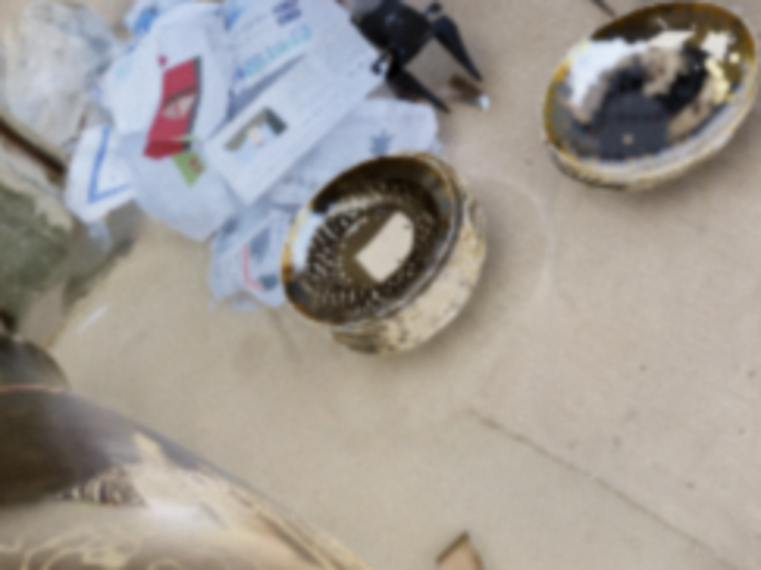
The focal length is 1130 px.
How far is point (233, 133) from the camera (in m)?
1.459
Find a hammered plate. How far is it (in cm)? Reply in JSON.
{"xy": [367, 230], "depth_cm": 120.3}
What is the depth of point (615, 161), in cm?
107.4
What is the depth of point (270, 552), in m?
0.715
